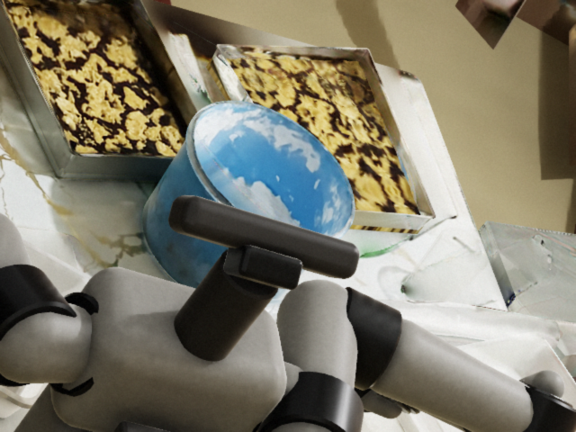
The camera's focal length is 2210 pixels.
Question: From this vantage point, how far off is the surface at (x=290, y=421) (feet)?
Answer: The depth is 6.7 ft.

Question: Can you tell how far the surface at (x=279, y=89) is from the camera (feet)?
Answer: About 10.9 ft.

Question: What's the distance to the surface at (x=212, y=348) from the camera position (feet)?
Answer: Looks like 6.5 ft.

Question: Which is the more distant of the surface at (x=38, y=92) and the surface at (x=297, y=377)?
Answer: My answer is the surface at (x=38, y=92).

Question: How far from the camera would you say the surface at (x=511, y=411) is (feet)?
Answer: It's roughly 7.3 ft from the lens.

Question: From this vantage point, how far off is the surface at (x=417, y=343) (feet)?
Answer: Somewhere near 7.2 ft.

